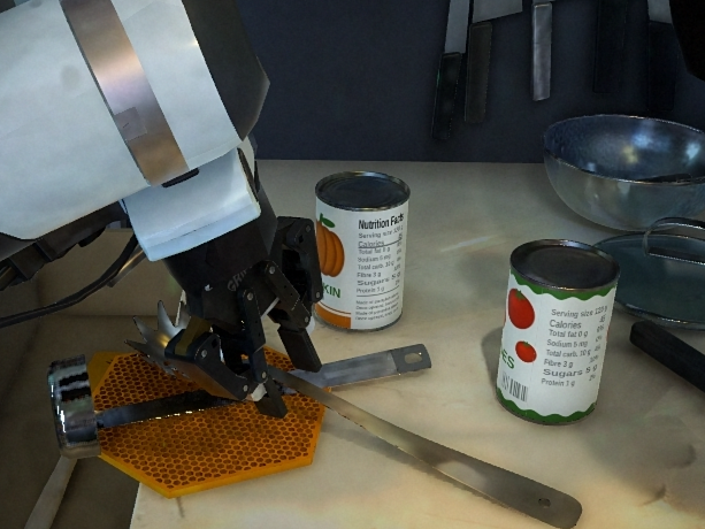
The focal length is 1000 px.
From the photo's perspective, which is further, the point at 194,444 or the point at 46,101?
the point at 194,444

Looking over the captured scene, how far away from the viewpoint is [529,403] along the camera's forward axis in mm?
714

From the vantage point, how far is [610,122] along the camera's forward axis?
1107 mm

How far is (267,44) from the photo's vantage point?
3.592ft

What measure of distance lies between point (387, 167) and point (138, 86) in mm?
744

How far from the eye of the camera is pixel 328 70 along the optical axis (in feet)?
3.644

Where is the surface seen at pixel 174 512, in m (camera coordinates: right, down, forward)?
(-0.112, 0.155, 0.626)

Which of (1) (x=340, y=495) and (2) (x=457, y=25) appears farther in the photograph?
(2) (x=457, y=25)

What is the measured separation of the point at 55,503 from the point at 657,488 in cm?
52.0

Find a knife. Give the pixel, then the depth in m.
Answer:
(611, 50), 1.092 m

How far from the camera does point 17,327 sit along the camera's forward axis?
109.4 cm

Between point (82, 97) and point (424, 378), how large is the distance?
1.385ft

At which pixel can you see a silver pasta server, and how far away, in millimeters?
[506, 488], 644 millimeters

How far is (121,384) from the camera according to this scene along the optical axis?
2.416 feet

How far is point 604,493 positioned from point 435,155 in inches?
22.89

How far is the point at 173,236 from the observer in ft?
1.659

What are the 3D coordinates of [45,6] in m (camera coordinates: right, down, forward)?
(-0.130, -0.109, 0.424)

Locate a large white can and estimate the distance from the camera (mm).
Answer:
(357,248), 787 mm

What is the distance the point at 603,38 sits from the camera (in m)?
1.086

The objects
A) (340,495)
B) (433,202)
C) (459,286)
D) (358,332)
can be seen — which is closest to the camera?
(340,495)
